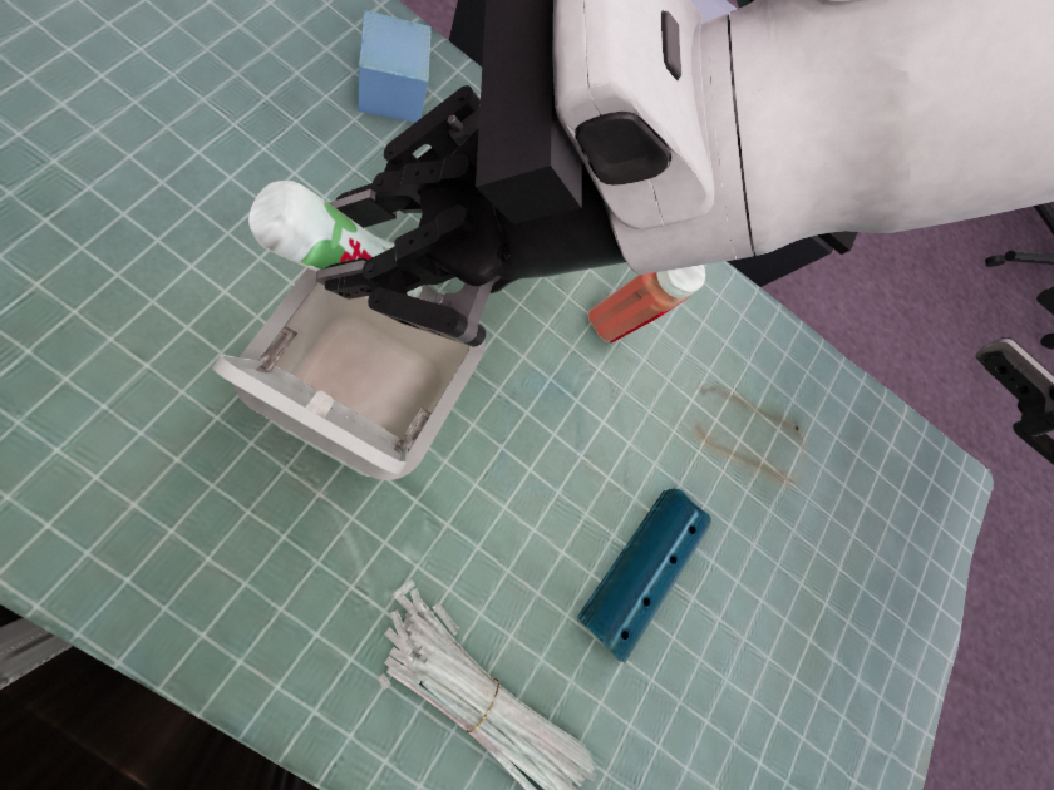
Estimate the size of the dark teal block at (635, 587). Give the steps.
True size: about 17.2 cm
Edge pixels: (600, 641), (692, 503)
Apparent size = sqrt((692 - 600)^2 + (641 - 503)^2) = 166 px
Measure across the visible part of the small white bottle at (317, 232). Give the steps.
True size: about 3.6 cm
Edge pixels: (298, 263), (334, 206)
Apparent size = sqrt((334 - 298)^2 + (263 - 206)^2) = 67 px
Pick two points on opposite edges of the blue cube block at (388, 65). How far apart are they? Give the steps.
True size: about 7.1 cm
Edge pixels: (358, 63), (428, 69)
Apparent size = sqrt((428 - 358)^2 + (69 - 63)^2) = 70 px
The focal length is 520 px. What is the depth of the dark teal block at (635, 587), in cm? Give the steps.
Depth = focal length * true size / apparent size = 520 * 17.2 / 166 = 53.9 cm
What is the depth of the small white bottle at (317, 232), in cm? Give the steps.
Depth = focal length * true size / apparent size = 520 * 3.6 / 67 = 27.9 cm
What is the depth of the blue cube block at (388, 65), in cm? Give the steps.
Depth = focal length * true size / apparent size = 520 * 7.1 / 70 = 52.7 cm
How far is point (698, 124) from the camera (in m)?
0.17
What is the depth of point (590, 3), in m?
0.14
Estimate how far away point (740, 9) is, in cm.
17.7
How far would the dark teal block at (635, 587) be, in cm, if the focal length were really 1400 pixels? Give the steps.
Depth = focal length * true size / apparent size = 1400 * 17.2 / 166 = 145.1 cm
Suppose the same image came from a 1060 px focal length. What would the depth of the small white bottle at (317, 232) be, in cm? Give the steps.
Depth = focal length * true size / apparent size = 1060 * 3.6 / 67 = 57.0 cm
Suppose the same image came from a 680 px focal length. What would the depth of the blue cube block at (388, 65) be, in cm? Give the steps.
Depth = focal length * true size / apparent size = 680 * 7.1 / 70 = 69.0 cm
